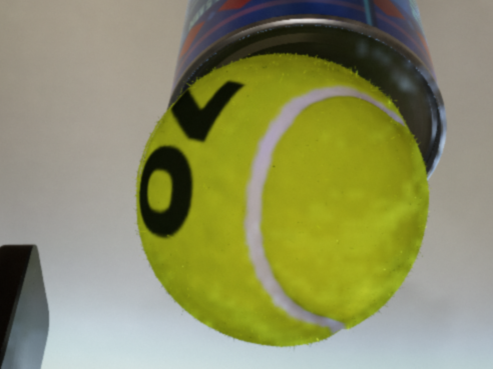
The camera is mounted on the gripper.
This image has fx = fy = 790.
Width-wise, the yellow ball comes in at 6.2 cm.
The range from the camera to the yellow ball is 15.3 cm.
